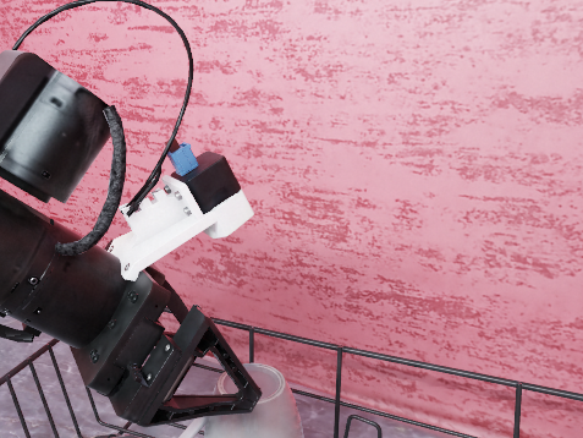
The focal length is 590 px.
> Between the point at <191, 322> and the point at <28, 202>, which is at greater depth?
the point at <28, 202>
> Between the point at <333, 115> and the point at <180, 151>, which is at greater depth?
the point at <333, 115>
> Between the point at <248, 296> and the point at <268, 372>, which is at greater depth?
the point at <248, 296>
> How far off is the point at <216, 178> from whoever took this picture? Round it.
approximately 14 inches
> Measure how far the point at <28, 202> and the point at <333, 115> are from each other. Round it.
approximately 19 inches
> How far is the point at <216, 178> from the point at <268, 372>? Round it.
approximately 7 inches
